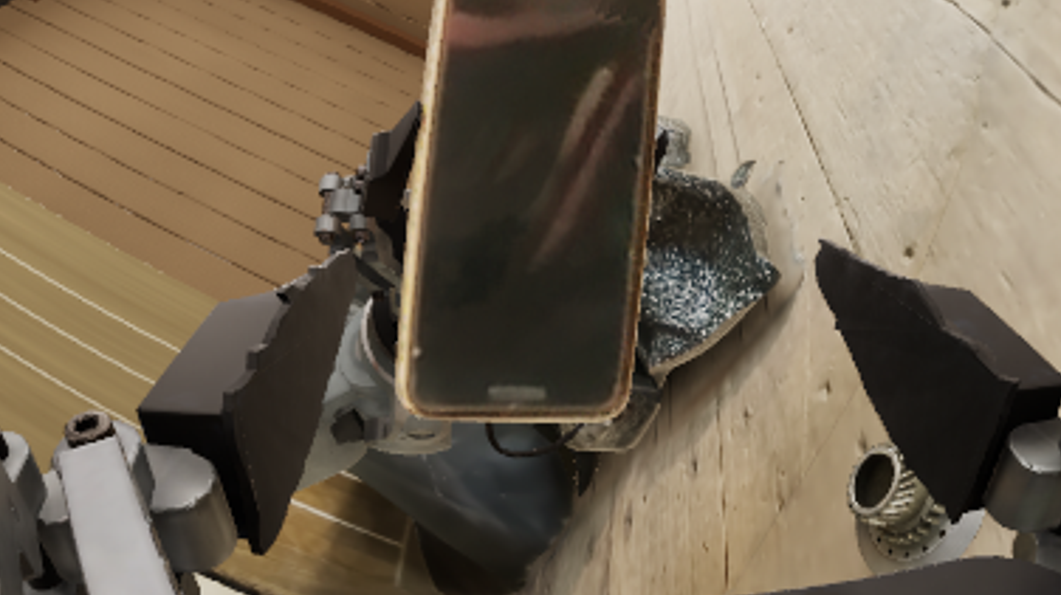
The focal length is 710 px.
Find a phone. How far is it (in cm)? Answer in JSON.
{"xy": [537, 294], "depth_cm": 22.1}
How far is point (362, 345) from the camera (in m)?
0.395
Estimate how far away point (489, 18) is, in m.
0.213
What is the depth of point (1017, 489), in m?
0.066
